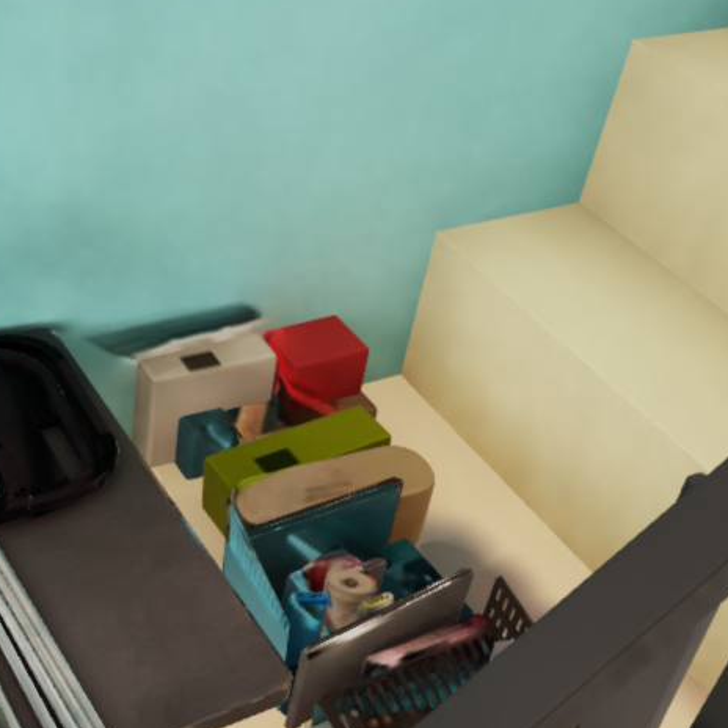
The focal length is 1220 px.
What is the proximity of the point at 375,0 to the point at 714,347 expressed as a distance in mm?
658

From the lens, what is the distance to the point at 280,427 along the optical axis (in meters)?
1.71

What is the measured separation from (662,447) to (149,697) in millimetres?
752

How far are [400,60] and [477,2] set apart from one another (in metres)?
0.13

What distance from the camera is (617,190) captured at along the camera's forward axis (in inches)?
75.53

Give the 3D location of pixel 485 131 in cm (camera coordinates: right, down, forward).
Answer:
(17.1, -32.9, 177.2)

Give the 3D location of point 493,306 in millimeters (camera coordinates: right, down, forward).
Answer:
(183, -80, 1767)

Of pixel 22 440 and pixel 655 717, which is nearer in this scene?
pixel 655 717

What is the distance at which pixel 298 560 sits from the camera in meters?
1.52

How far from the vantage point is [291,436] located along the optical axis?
5.490ft

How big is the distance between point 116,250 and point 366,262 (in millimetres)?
415

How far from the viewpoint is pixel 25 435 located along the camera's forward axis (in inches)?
52.41

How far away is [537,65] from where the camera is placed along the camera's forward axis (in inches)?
69.01

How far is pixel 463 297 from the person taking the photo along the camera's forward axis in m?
1.82

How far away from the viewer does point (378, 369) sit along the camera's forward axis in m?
1.96
